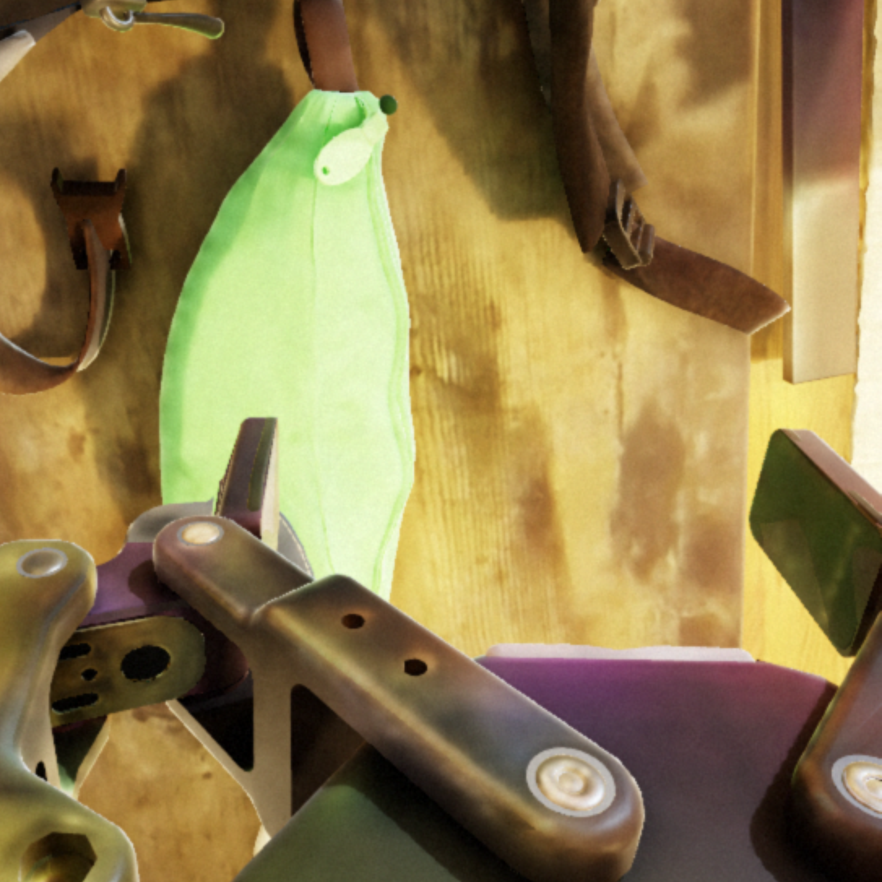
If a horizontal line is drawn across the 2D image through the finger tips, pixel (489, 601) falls below it.
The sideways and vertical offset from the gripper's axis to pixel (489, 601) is 2.4 cm to the right and 14.1 cm down.
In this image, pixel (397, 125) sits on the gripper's left.
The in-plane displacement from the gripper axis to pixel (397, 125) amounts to 1.6 cm to the left and 4.1 cm up.
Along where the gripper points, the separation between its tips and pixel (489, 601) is 14.2 cm.
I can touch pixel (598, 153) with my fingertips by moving 4.8 cm to the right, 3.4 cm up and 14.3 cm forward.
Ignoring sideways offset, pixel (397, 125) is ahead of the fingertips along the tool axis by 16.4 cm.
